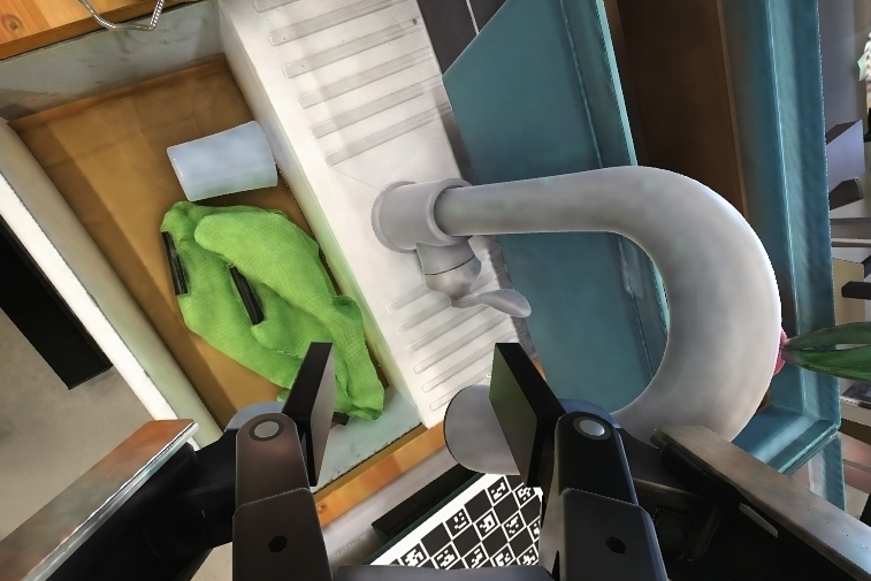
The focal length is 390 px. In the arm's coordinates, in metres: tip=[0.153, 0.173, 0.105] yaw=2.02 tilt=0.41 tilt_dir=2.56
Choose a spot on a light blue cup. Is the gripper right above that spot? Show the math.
Light blue cup: pixel (204, 163)
Spot straight below the gripper: (317, 293)
Gap right in the picture ≈ -0.073 m
Gap up in the picture ≈ 0.094 m
Picture right, in the arm's axes = (cos(yaw), sin(yaw)) = (cos(2.02), sin(2.02)) = (-0.434, 0.901)
Picture up, in the arm's axes = (-sin(yaw), cos(yaw)) = (-0.901, -0.434)
Move = gap right × picture right + gap up × picture up = -0.073 × (-0.434, 0.901) + 0.094 × (-0.901, -0.434) = (-0.053, -0.107) m
New position = tip + move = (0.153, 0.173) + (-0.053, -0.107) = (0.100, 0.066) m
Length of the move = √((-0.053)² + (-0.107)²) = 0.119 m
Lined up (within 0.02 m)? 0.119 ≥ 0.02, so no
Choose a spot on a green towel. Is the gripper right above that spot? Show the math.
Green towel: pixel (281, 280)
Spot straight below the gripper: (317, 293)
Gap right in the picture ≈ -0.026 m
Gap up in the picture ≈ 0.011 m
Picture right, in the arm's axes = (cos(yaw), sin(yaw)) = (cos(2.02), sin(2.02)) = (-0.434, 0.901)
Picture up, in the arm's axes = (-sin(yaw), cos(yaw)) = (-0.901, -0.434)
Move = gap right × picture right + gap up × picture up = -0.026 × (-0.434, 0.901) + 0.011 × (-0.901, -0.434) = (0.001, -0.028) m
New position = tip + move = (0.153, 0.173) + (0.001, -0.028) = (0.154, 0.145) m
Length of the move = √(0.001² + (-0.028)²) = 0.028 m
Lined up (within 0.02 m)? 0.028 ≥ 0.02, so no
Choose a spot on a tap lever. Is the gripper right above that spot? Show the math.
Tap lever: pixel (456, 290)
Spot straight below the gripper: (317, 293)
Gap right in the picture ≈ 0.070 m
Gap up in the picture ≈ 0.012 m
Picture right, in the arm's axes = (cos(yaw), sin(yaw)) = (cos(2.02), sin(2.02)) = (-0.434, 0.901)
Picture up, in the arm's axes = (-sin(yaw), cos(yaw)) = (-0.901, -0.434)
Move = gap right × picture right + gap up × picture up = 0.070 × (-0.434, 0.901) + 0.012 × (-0.901, -0.434) = (-0.041, 0.058) m
New position = tip + move = (0.153, 0.173) + (-0.041, 0.058) = (0.112, 0.231) m
Length of the move = √((-0.041)² + 0.058²) = 0.071 m
Lined up (within 0.02 m)? 0.071 ≥ 0.02, so no
